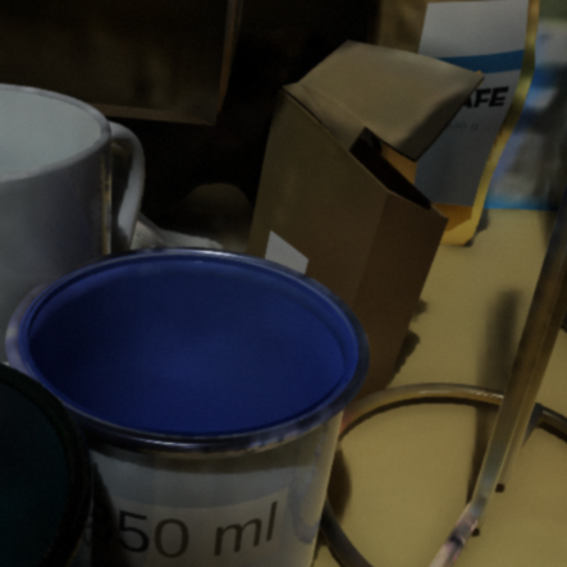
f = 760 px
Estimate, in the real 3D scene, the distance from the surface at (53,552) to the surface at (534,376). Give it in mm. 185 millimetres
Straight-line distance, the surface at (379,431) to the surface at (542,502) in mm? 69 millimetres
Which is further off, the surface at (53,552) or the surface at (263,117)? The surface at (263,117)
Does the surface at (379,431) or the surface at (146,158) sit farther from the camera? The surface at (146,158)
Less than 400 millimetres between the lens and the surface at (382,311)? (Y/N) Y
